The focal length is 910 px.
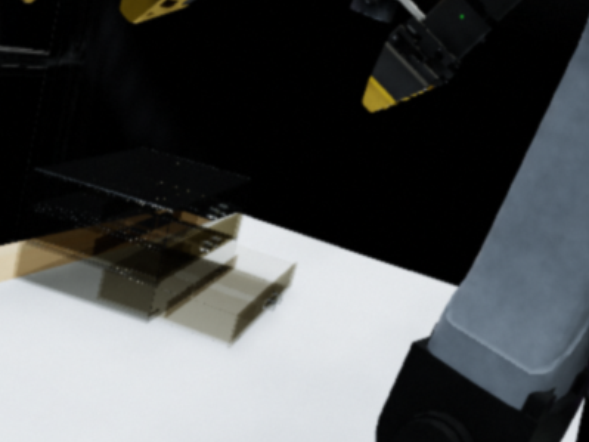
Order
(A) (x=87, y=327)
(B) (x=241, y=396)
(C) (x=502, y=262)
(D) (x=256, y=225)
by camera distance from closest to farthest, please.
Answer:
(C) (x=502, y=262) → (B) (x=241, y=396) → (A) (x=87, y=327) → (D) (x=256, y=225)

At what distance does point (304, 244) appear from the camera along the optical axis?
3.880 ft

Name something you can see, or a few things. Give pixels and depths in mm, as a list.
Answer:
- translucent brown drawer box (188, 262): 854 mm

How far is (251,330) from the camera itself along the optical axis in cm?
83.9

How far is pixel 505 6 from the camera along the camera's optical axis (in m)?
0.909

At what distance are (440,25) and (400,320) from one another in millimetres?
311

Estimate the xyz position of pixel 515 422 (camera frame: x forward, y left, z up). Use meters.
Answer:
(0.366, -0.089, -0.081)

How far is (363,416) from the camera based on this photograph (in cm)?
71.5

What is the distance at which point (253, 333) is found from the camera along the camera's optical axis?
83.2 cm

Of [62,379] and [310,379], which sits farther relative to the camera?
[310,379]

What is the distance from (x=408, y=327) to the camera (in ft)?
3.158

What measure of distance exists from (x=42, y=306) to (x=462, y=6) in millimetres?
493

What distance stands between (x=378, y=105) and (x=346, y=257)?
0.299m

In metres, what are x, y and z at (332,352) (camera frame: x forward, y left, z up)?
(0.835, -0.035, -0.120)

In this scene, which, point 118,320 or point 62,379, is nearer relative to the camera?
point 62,379

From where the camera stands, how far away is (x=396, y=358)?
33.91 inches

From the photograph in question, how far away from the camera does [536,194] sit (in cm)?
36.4

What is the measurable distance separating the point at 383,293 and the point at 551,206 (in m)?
0.705
